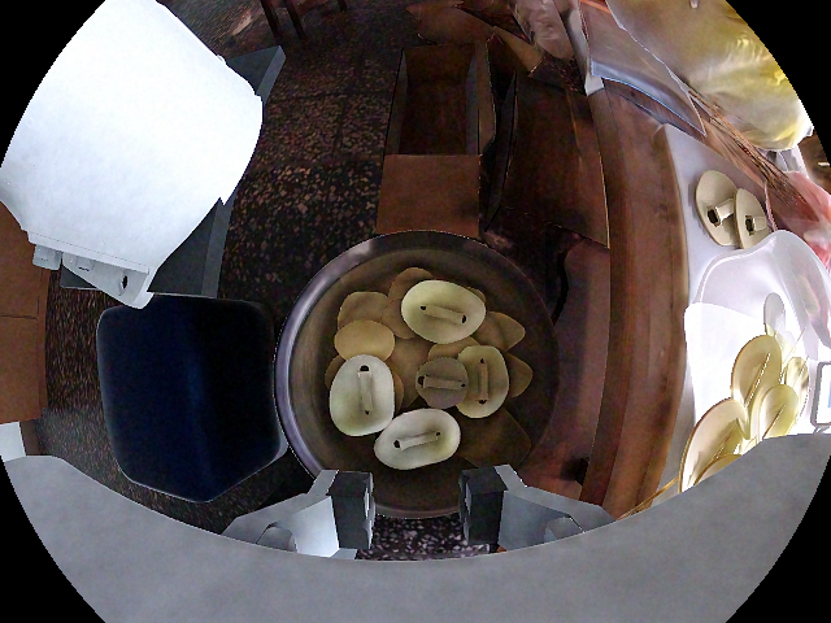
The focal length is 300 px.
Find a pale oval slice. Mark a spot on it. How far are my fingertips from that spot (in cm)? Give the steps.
Where the fingertips would meet: at (416, 489), depth ~ 8.1 cm
Pale oval slice: at (365, 396), depth ~ 28.6 cm
Ahead = object depth - fingertip depth = 28.6 - 8.1 = 20.5 cm
Right of the fingertips ~ -4.9 cm
Down from the fingertips ~ 2.9 cm
Straight-line distance = sqrt(ahead**2 + right**2 + down**2) = sqrt(20.5**2 + (-4.9)**2 + 2.9**2) = 21.3 cm
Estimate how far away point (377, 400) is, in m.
0.29
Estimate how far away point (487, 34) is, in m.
0.46
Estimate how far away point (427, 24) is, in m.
0.54
